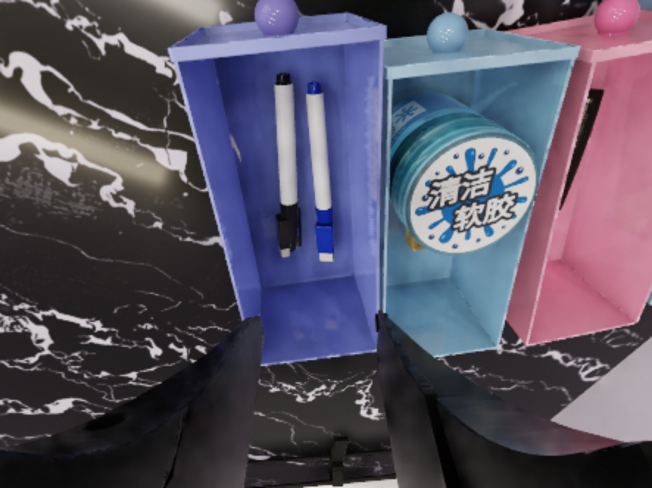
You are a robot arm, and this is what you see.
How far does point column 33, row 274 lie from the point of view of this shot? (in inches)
10.3 inches
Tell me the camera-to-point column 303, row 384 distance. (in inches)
14.0 inches
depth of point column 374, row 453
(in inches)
16.6 inches
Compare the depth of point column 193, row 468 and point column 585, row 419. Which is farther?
point column 585, row 419
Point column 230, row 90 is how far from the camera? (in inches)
8.5 inches
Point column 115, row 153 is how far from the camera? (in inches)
8.9 inches
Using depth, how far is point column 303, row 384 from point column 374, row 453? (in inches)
5.3 inches
